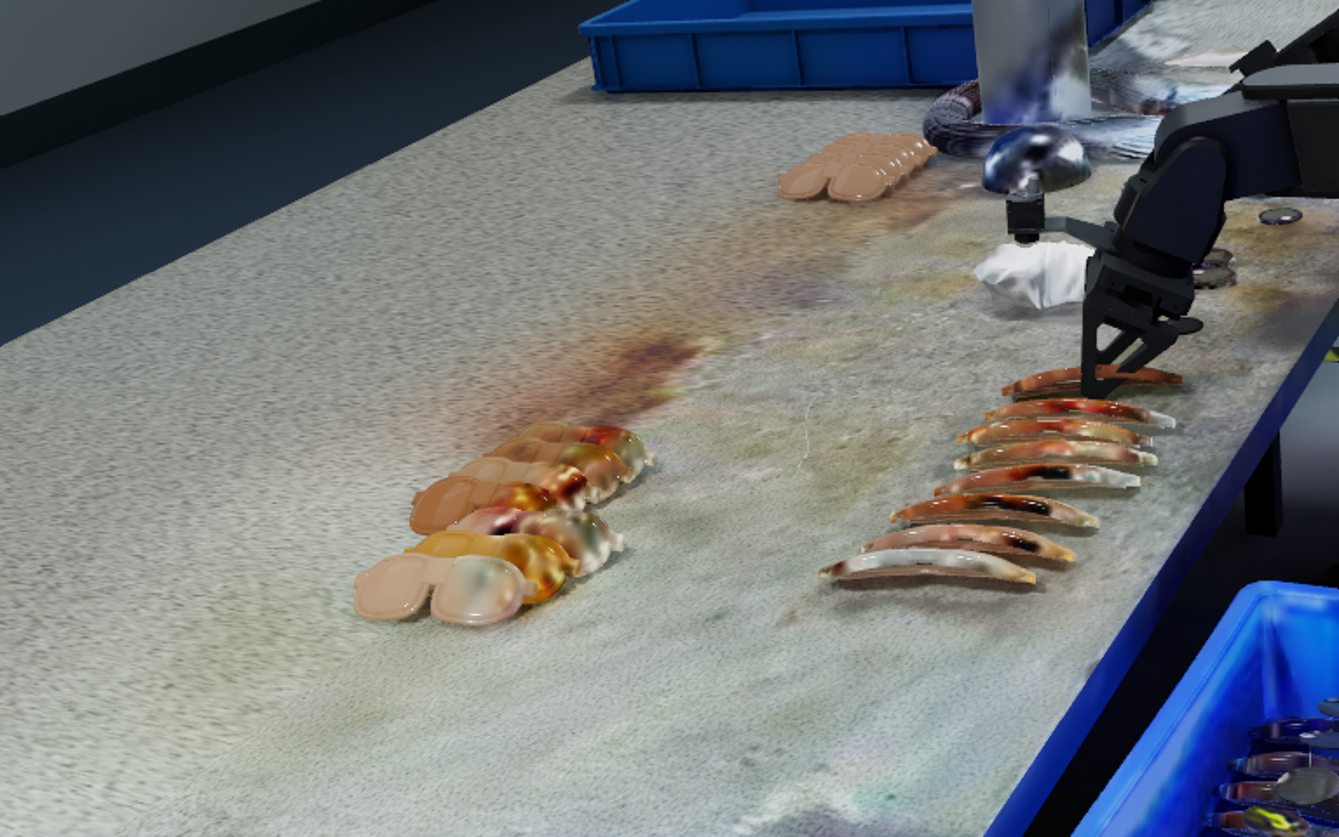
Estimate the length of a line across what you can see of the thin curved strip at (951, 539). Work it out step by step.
True size ~ 10.8 cm
Opposite edges: (879, 537), (1061, 544)
Size in pixels = sqrt((1061 - 879)**2 + (544 - 537)**2) = 182 px
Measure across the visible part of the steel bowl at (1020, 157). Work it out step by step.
True size ~ 9.3 cm
Opposite edges: (985, 161), (1085, 156)
Size in pixels = sqrt((1085 - 985)**2 + (161 - 156)**2) = 100 px
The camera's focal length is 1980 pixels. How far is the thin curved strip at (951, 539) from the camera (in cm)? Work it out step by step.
Distance = focal length * true size / size in pixels = 1980 * 10.8 / 182 = 117.5 cm
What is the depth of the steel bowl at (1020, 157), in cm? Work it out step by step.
Distance = focal length * true size / size in pixels = 1980 * 9.3 / 100 = 184.1 cm
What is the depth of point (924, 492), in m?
1.30
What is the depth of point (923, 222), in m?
1.82
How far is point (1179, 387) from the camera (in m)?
1.39
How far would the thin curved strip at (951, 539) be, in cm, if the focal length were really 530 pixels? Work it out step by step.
Distance = focal length * true size / size in pixels = 530 * 10.8 / 182 = 31.5 cm
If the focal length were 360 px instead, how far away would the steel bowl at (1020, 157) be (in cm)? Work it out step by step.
Distance = focal length * true size / size in pixels = 360 * 9.3 / 100 = 33.5 cm
